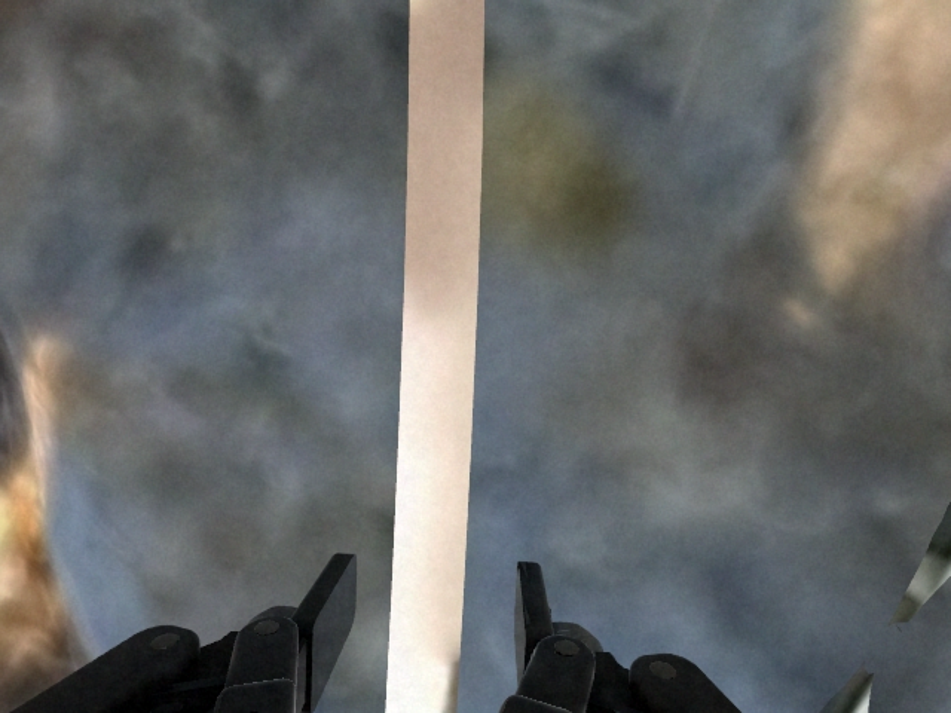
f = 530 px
How far is the spot at pixel (865,688) from where the picture was taken? Answer in a sentence.
=> From the viewpoint of this photo, the spot at pixel (865,688) is 175 millimeters away.
How far is the spot at pixel (448,171) from where the picture was taken? Answer in a sentence.
=> From the viewpoint of this photo, the spot at pixel (448,171) is 155 millimeters away.
How far is the spot at pixel (445,106) from where the picture was taken? Answer in a sentence.
=> From the viewpoint of this photo, the spot at pixel (445,106) is 155 millimeters away.
I'm trying to aim at the spot at pixel (448,171) — tell me the sideways and up/down shift. Answer in a sentence.
=> To line the gripper up with the spot at pixel (448,171), it should move 3 millimeters right and 123 millimeters up.
Tell me the horizontal and vertical moves to align the end effector with the spot at pixel (865,688). Answer in a sentence.
=> Depth aside, aligning with the spot at pixel (865,688) needs a move of 140 millimeters right and 42 millimeters down.
